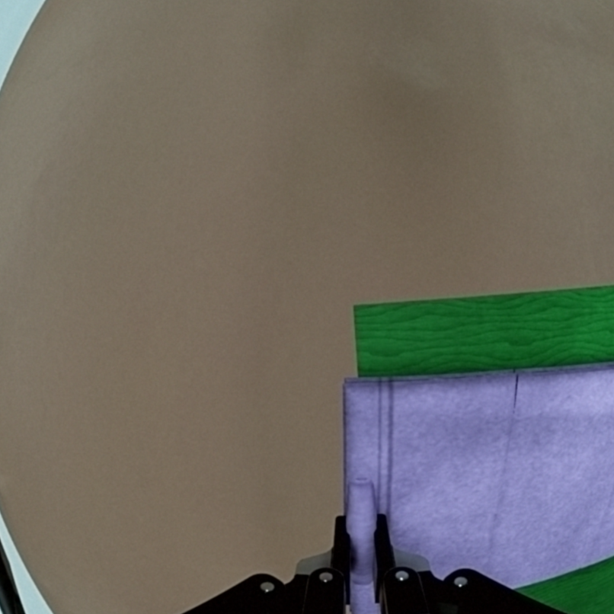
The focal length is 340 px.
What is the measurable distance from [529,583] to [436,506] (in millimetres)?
106

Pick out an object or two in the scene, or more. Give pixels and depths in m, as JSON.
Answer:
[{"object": "folded purple cloth", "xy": [465, 501], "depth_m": 0.128}]

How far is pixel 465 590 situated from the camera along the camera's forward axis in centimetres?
6.9

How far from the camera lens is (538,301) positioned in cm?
13.0

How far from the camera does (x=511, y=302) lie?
0.132 meters

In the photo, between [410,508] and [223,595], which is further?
[410,508]

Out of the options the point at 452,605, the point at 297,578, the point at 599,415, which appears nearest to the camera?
the point at 452,605

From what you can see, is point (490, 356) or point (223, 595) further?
point (490, 356)

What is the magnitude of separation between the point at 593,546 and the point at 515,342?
160 mm

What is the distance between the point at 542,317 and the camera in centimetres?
13.0

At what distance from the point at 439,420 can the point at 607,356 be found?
0.102 m

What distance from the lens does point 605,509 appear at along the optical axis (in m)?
0.118

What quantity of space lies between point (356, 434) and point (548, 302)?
107mm

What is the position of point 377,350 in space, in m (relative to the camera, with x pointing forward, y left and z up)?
(0.142, -0.030, -0.019)

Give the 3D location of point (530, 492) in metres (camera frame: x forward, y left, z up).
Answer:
(0.124, -0.106, -0.094)

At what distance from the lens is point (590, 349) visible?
0.415 ft

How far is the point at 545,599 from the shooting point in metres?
0.130

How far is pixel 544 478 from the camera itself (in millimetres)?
123
